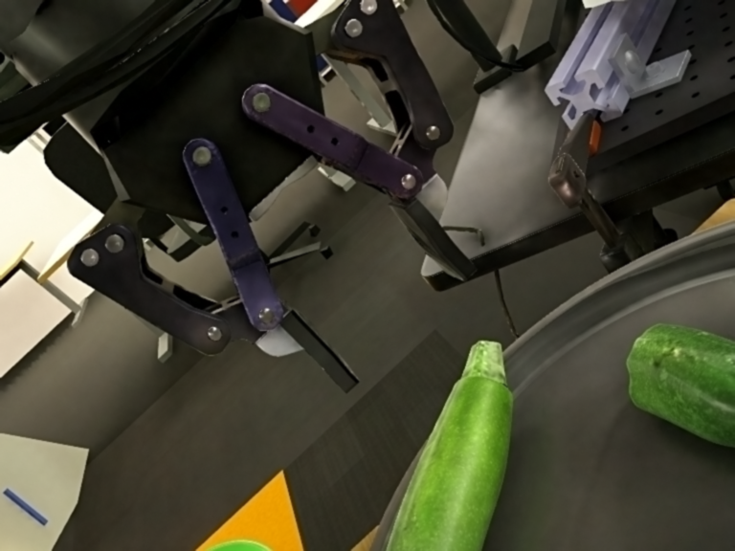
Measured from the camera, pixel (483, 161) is 66.6 cm away.
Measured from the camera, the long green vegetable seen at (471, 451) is 33.4 cm away.
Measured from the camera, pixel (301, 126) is 22.5 cm away.
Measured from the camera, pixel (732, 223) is 36.0 cm away.
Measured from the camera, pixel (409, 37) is 23.3 cm away.
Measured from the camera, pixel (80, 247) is 22.0 cm away.
